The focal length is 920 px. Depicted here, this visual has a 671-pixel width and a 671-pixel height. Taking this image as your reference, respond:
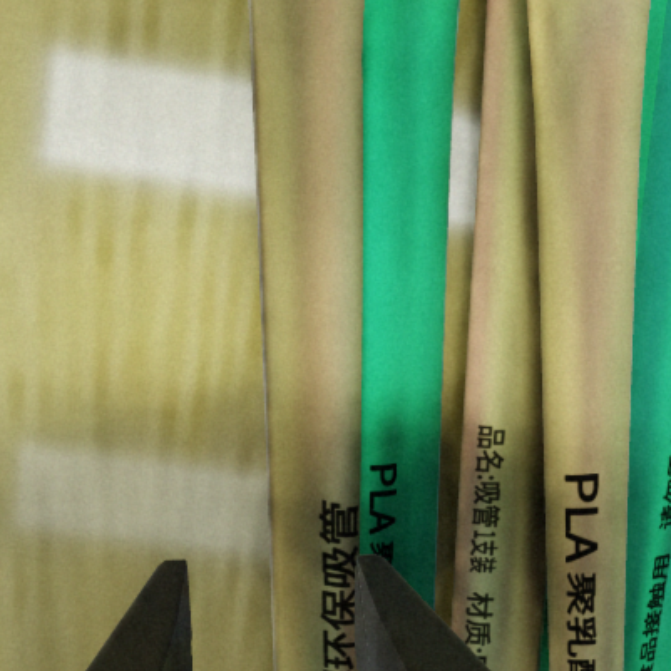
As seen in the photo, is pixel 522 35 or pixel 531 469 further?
pixel 531 469

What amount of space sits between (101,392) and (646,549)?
78 mm

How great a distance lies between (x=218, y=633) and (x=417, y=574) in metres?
0.033

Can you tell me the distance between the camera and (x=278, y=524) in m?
0.130

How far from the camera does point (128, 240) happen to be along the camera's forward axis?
111mm

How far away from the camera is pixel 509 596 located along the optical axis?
0.451 ft

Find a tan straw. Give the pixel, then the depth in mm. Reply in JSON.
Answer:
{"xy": [317, 260], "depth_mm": 109}

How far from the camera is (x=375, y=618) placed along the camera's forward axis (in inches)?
3.85

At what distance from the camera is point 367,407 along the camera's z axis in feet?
0.387

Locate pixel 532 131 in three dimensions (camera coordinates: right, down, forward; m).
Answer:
(0.022, -0.023, 0.105)

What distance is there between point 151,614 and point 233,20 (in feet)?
0.210

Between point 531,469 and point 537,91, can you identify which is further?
point 531,469

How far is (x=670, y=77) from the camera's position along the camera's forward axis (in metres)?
0.104

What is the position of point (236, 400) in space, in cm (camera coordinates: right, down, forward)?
(-1.3, 0.9, 12.4)

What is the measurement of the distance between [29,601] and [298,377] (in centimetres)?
5.7

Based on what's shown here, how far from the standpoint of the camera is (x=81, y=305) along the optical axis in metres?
0.115

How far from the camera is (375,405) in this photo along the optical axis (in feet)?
0.386
